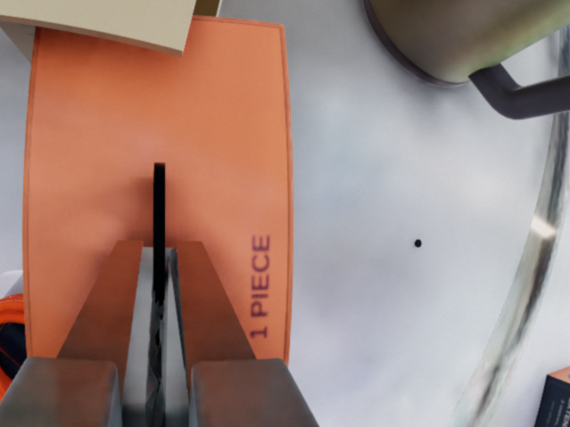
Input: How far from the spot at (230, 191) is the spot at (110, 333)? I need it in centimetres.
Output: 4.2 cm
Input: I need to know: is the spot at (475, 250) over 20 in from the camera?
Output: no
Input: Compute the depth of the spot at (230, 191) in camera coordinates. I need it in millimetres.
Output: 75 mm
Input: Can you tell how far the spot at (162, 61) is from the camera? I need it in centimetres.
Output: 7.1 cm
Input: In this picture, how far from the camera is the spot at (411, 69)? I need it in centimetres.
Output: 29.9 cm
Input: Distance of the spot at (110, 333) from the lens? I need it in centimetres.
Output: 3.7 cm
